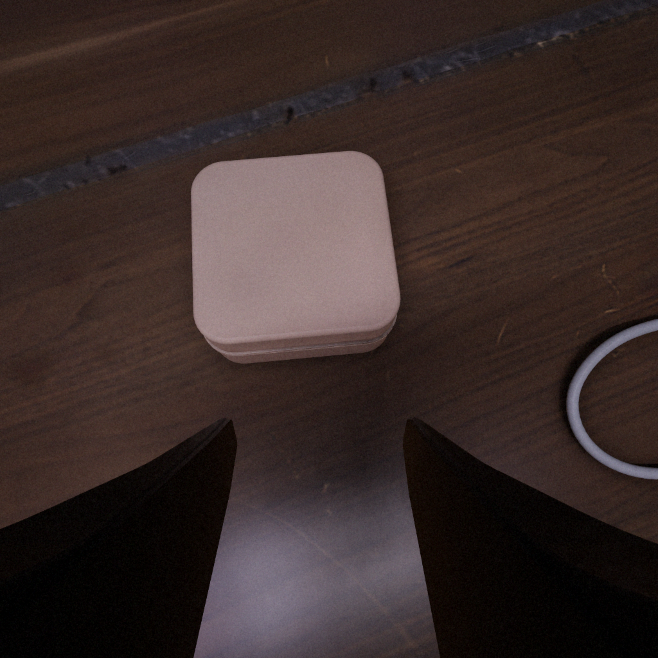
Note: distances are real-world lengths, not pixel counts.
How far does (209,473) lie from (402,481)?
0.171 meters

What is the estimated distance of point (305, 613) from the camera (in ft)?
0.763

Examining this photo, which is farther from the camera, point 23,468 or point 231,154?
point 231,154

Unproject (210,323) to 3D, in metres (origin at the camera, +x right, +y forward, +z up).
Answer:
(-0.054, 0.221, 0.002)

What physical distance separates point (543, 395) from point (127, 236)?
10.03 inches

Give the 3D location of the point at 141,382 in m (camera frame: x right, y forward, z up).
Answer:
(-0.102, 0.263, -0.029)

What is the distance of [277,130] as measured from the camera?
307 mm

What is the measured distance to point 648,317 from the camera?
273 mm

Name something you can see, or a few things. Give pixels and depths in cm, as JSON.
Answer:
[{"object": "light pink box", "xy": [297, 216], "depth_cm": 23.5}, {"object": "white power strip cord", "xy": [617, 466], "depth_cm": 24.3}]

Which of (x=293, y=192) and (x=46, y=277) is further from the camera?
(x=46, y=277)

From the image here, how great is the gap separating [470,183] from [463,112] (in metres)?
0.052

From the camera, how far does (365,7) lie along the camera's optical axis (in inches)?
13.15

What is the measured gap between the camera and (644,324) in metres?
0.243

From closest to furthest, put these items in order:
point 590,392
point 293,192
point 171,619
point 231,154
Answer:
1. point 171,619
2. point 293,192
3. point 590,392
4. point 231,154

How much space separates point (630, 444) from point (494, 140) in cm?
19.5

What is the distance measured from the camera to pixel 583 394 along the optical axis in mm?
261

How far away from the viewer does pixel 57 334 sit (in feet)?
0.888

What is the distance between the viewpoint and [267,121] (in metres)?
0.309
